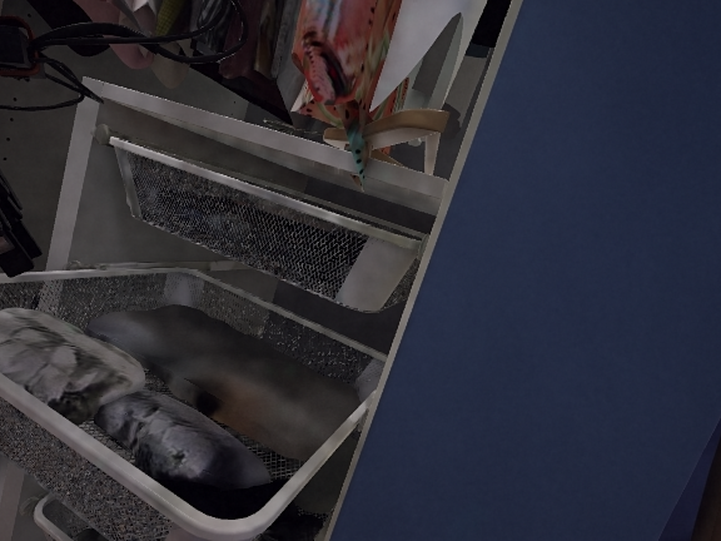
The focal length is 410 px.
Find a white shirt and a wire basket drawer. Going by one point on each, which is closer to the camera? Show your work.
White shirt: at (413, 35), depth ≈ 27.4 cm
Wire basket drawer: at (383, 258), depth ≈ 41.6 cm
Comparison: 27.4 < 41.6
Answer: white shirt
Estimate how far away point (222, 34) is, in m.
0.569
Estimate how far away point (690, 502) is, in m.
0.816
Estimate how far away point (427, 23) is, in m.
0.267
